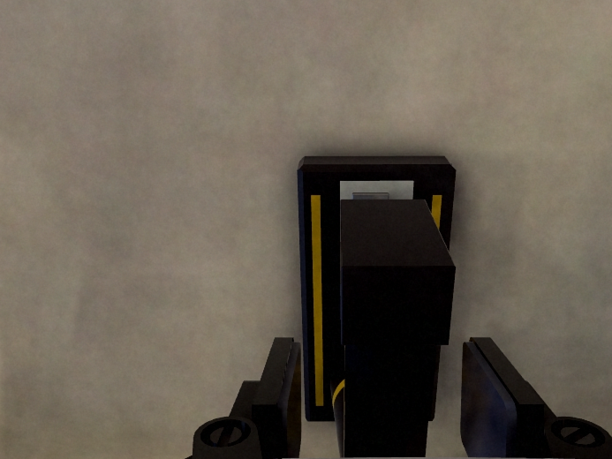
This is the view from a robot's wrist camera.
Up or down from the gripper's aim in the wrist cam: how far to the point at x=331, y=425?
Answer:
Down by 5.3 cm
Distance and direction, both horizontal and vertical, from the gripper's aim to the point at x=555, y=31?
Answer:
Right by 5.7 cm, up by 10.5 cm
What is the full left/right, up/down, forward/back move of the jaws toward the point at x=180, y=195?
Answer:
Left by 6.9 cm, up by 5.1 cm, forward by 4.1 cm
